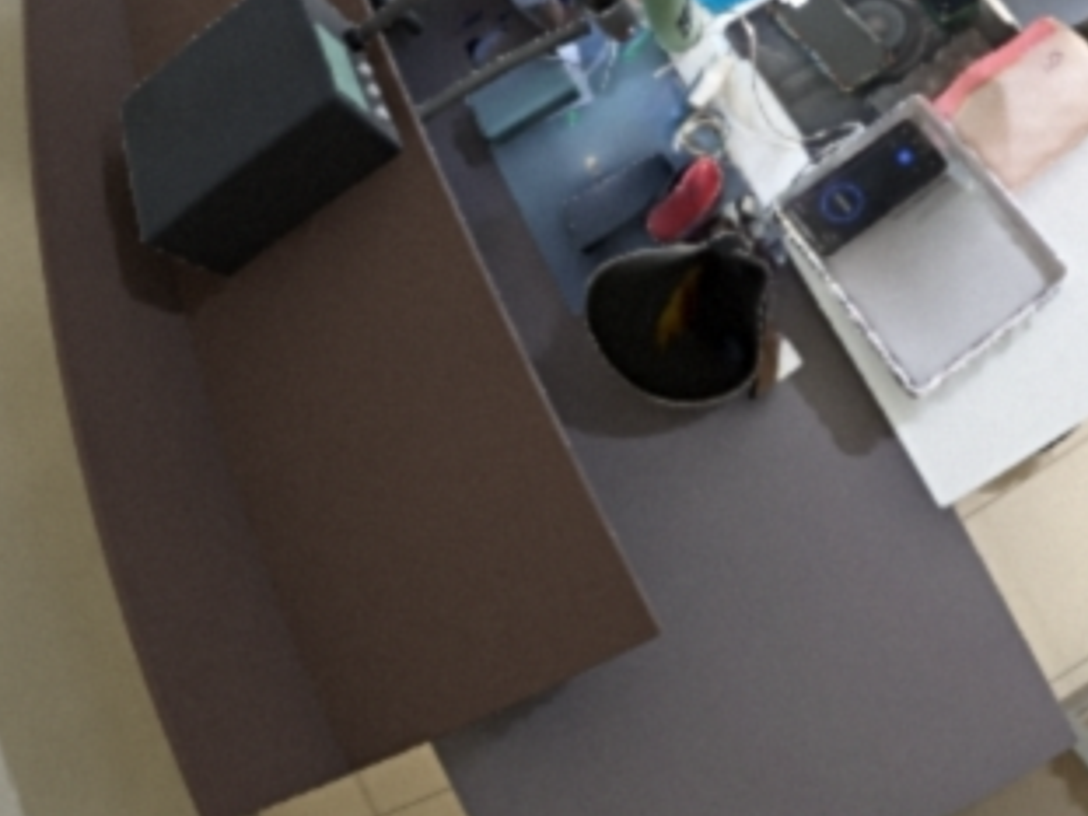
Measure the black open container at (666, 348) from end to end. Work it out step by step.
Actual size ≈ 19.6 cm
Opposite edges: (594, 344), (762, 308)
Size in the image = √((762 − 594)² + (344 − 308)²) = 172 px
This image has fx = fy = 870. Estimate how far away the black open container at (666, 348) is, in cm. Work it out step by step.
Distance = focal length × actual size / size in the image = 870 × 19.6 / 172 = 99.1 cm
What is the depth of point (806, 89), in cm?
105.1
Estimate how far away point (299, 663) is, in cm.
71.9
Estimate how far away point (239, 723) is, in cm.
60.2
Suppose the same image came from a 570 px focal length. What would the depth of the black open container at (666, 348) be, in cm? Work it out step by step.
Distance = focal length × actual size / size in the image = 570 × 19.6 / 172 = 65.0 cm
